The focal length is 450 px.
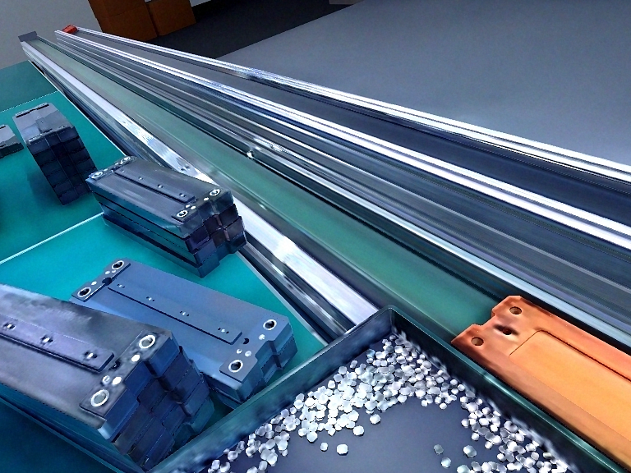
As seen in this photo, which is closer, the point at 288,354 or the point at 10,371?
the point at 10,371

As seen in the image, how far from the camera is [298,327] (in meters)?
0.28

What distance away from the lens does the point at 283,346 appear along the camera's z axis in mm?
254

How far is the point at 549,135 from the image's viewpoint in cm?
82.0

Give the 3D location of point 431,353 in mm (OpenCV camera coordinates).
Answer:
(60, 61, 236)

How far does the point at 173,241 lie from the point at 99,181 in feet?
0.42

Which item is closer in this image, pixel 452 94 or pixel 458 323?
pixel 458 323

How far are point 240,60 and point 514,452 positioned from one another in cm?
173.7

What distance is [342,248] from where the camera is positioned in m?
0.35

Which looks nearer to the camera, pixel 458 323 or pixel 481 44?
pixel 458 323

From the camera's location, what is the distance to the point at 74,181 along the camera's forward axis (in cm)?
49.5

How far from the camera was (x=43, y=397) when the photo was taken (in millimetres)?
191

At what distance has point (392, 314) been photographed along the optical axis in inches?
9.98

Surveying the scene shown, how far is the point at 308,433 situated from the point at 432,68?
46.13 inches

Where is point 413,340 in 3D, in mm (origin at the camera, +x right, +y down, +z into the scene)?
(52, 56, 245)

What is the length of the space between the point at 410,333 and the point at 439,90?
95.5 centimetres

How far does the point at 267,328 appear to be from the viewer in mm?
258
